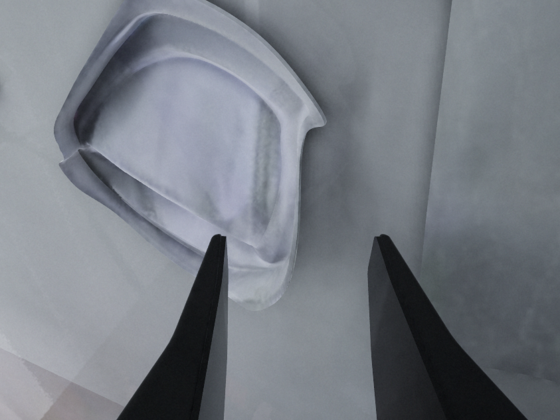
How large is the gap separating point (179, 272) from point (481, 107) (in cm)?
13.4

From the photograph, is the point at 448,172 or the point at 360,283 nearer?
the point at 448,172

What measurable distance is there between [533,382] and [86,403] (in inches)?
14.06

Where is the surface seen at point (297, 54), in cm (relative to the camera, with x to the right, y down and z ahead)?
(0.4, -3.7, 10.6)

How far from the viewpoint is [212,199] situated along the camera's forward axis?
0.397 ft

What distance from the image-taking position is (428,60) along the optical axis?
0.096m

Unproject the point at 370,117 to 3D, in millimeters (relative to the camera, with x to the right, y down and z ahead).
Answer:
(22, -22, 109)

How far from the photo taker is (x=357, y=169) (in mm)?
120

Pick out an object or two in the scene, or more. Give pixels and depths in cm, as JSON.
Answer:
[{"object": "dented white container", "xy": [159, 107], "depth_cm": 11.7}]

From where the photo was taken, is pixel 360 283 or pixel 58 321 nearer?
pixel 360 283

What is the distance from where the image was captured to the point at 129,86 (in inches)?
4.63

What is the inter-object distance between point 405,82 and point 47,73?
0.113 metres

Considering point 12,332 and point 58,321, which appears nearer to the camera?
point 58,321

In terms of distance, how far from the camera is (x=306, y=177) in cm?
12.8

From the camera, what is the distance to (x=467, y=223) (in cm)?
11.1

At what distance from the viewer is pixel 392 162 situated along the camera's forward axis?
0.376 ft

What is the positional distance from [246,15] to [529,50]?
60mm

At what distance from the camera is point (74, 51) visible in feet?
0.432
